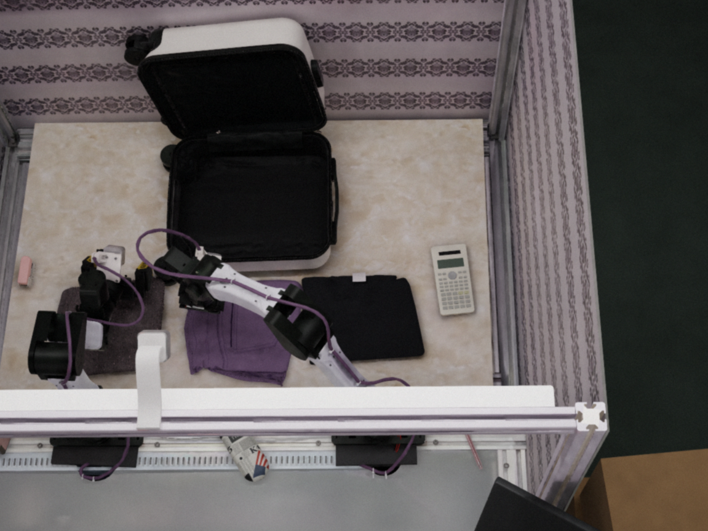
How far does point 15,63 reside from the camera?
2688 millimetres

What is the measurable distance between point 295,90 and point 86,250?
0.623 m

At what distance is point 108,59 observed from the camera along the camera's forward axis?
268.0cm

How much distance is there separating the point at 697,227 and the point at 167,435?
7.883 feet

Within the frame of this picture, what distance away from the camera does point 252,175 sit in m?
2.810

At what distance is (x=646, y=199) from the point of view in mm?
3642

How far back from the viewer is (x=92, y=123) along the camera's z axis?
2905 mm

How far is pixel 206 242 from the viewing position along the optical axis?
2.737 m

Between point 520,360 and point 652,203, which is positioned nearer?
point 520,360

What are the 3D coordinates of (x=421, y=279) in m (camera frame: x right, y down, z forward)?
(0.153, 0.031, 2.700)

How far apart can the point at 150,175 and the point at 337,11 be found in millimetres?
642

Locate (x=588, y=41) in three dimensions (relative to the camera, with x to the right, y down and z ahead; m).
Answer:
(0.773, -0.739, 3.895)

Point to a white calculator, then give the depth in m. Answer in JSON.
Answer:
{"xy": [449, 282], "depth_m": 2.679}

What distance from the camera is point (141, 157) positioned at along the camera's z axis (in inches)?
112.58

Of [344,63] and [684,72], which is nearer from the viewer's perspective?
[344,63]

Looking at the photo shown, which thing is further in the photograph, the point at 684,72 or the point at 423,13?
the point at 684,72

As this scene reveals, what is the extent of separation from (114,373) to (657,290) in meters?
1.702

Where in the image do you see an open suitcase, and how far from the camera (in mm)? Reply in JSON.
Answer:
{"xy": [231, 87], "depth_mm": 2621}

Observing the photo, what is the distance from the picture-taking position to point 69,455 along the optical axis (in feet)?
8.337

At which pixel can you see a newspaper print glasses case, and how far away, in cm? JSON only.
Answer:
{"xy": [256, 460], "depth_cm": 249.3}
